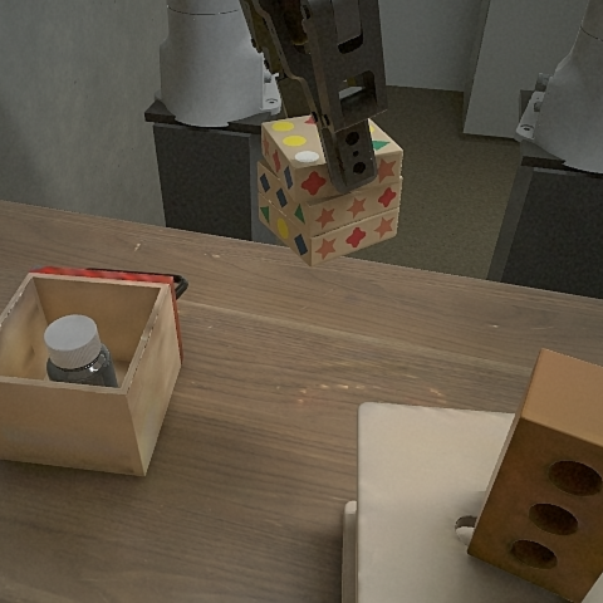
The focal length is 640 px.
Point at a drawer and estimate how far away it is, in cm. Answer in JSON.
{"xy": [124, 427], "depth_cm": 42.3}
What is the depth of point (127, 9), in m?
1.612
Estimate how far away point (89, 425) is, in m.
0.427
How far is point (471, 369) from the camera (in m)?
0.530
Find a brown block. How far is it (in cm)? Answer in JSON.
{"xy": [564, 421], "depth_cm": 22.7}
